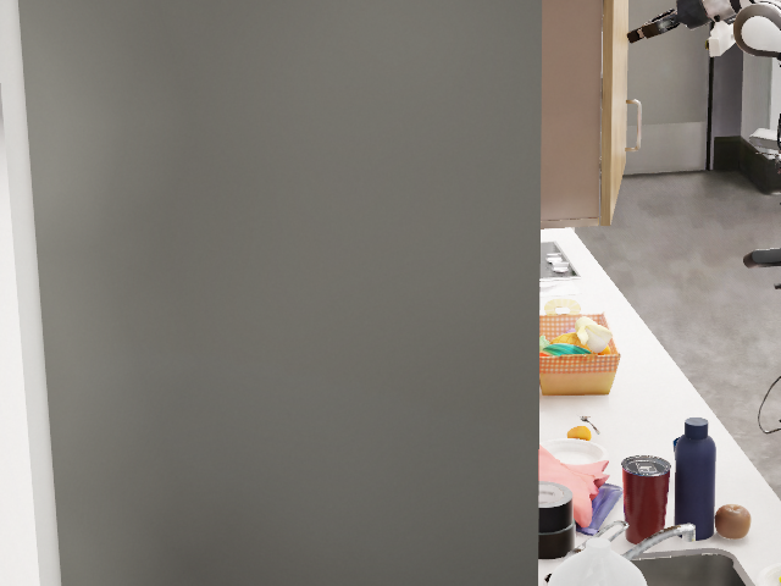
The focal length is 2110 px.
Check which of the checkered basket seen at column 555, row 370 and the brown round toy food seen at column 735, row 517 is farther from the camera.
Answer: The more distant is the checkered basket.
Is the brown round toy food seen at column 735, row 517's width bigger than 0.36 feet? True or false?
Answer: False.
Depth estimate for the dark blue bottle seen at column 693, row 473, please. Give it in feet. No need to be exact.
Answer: Depth: 12 feet.
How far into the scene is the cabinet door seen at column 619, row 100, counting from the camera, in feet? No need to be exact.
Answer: About 14 feet from the camera.
